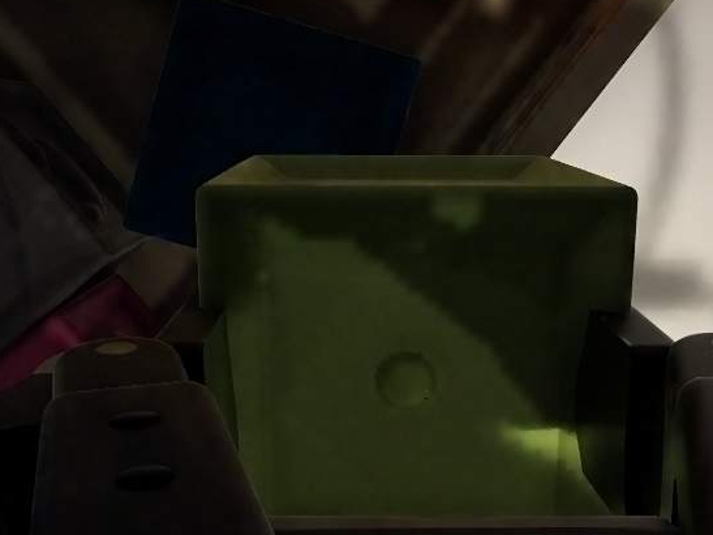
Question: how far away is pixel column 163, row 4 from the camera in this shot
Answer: 23.5 centimeters

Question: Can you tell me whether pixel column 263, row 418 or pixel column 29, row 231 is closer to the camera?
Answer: Pixel column 263, row 418

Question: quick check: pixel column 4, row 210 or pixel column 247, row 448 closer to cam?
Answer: Pixel column 247, row 448

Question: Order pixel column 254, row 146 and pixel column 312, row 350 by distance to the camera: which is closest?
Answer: Pixel column 312, row 350

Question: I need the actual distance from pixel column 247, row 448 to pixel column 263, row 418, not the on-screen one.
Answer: 0.4 centimeters

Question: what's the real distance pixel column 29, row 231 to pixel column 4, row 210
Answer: 0.7 centimeters

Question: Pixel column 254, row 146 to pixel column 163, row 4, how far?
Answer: 6.9 centimeters

